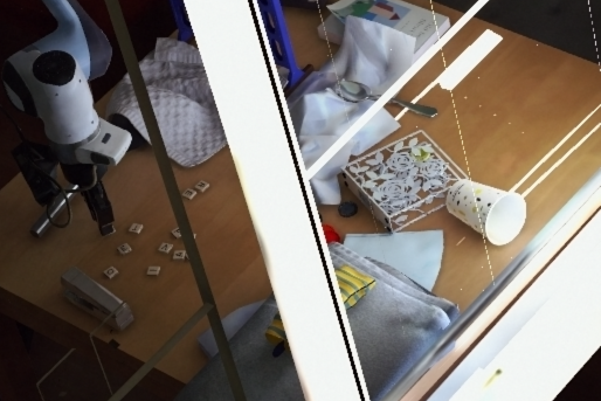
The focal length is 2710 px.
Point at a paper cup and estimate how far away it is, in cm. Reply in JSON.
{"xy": [462, 204], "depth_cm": 426.7}
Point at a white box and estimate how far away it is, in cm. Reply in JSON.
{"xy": [402, 157], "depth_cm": 441.1}
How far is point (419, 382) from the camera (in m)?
4.10
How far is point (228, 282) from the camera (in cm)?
433.4
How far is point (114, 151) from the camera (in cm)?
429.5
